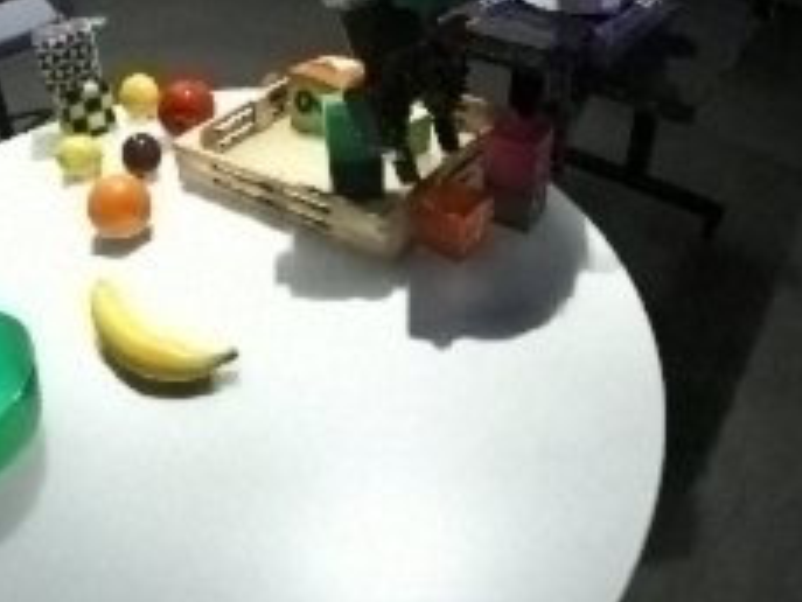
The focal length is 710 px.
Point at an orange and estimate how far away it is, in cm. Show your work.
Position in the image: (120, 204)
Opposite edges: (87, 204), (154, 204)
Size in the image = 154 − 87 = 67 px
Actual size ≈ 7.1 cm
Distance from the camera = focal length × actual size ÷ size in the image = 710 × 7.1 ÷ 67 = 75.2 cm
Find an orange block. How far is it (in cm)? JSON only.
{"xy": [464, 215], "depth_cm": 63.9}
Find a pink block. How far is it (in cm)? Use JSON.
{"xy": [506, 152], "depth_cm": 64.8}
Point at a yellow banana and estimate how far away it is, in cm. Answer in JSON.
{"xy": [106, 306], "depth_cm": 60.6}
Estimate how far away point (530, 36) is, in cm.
100.0
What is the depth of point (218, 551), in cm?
46.3
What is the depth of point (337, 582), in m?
0.440
